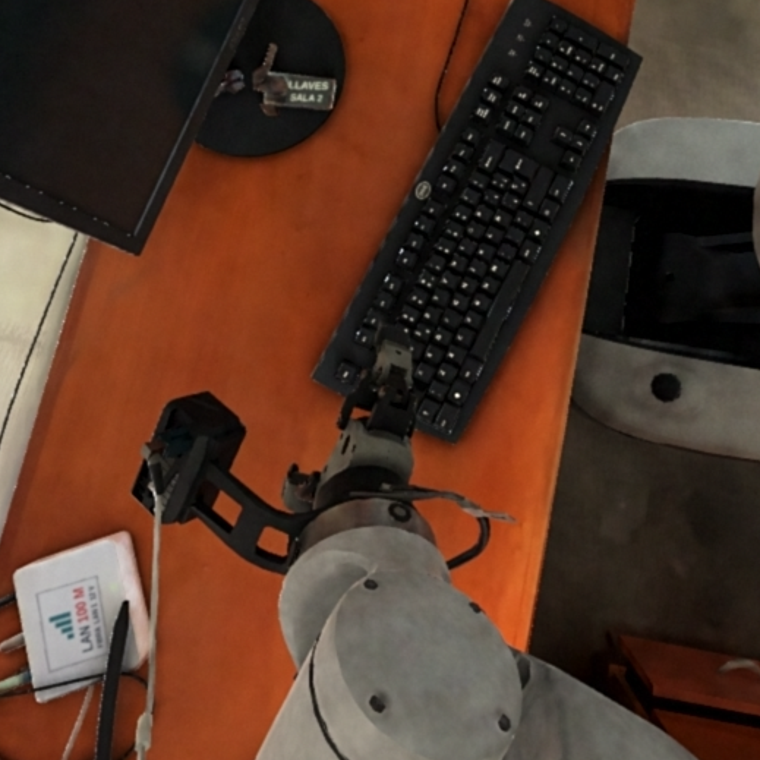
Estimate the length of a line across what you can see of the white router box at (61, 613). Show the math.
Real span: about 10.8 cm
Opposite edges: (51, 555), (73, 679)
Span in pixels = sqrt((73 - 51)^2 + (679 - 555)^2) = 126 px
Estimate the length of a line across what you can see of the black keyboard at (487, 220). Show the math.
Real span: about 16.1 cm
Opposite edges: (414, 181), (554, 256)
Span in pixels = sqrt((554 - 414)^2 + (256 - 181)^2) = 159 px
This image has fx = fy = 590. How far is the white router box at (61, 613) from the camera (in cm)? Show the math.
Distance from the camera = focal length * real span / span in pixels = 590 * 10.8 / 126 = 50.6 cm
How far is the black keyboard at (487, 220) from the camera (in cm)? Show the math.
Distance from the camera = focal length * real span / span in pixels = 590 * 16.1 / 159 = 59.7 cm
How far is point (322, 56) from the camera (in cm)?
63.1
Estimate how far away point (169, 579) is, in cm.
55.8
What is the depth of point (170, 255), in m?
0.60
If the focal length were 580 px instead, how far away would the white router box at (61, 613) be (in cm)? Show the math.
Distance from the camera = focal length * real span / span in pixels = 580 * 10.8 / 126 = 49.7 cm
